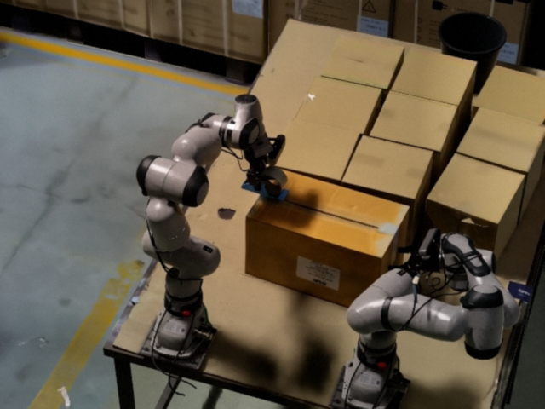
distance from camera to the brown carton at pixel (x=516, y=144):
4.7 metres
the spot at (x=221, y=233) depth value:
4.8 metres
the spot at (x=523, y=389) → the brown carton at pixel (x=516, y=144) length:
1.2 metres
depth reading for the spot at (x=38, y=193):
6.2 metres
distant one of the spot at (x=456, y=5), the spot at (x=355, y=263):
The spot at (x=456, y=5)
